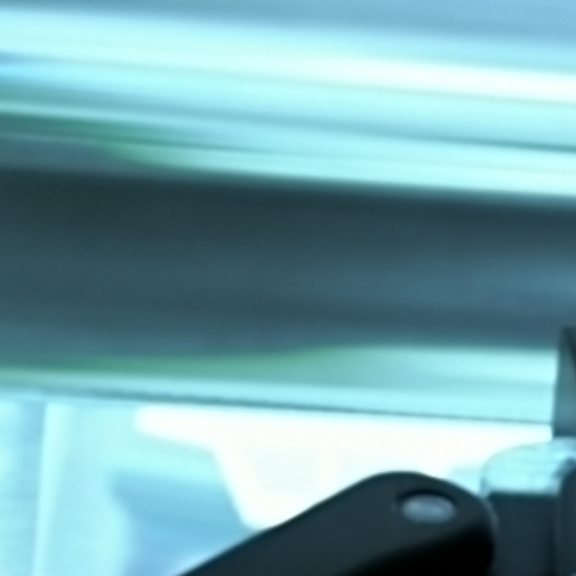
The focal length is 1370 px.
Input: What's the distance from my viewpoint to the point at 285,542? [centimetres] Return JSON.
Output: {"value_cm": 11}
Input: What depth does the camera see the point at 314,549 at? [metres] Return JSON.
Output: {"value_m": 0.11}
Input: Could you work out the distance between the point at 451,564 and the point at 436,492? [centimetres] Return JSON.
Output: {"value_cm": 1}
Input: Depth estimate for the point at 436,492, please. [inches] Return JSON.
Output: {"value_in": 5}
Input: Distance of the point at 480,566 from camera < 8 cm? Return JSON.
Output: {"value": false}
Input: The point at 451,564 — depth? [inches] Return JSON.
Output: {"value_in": 4}
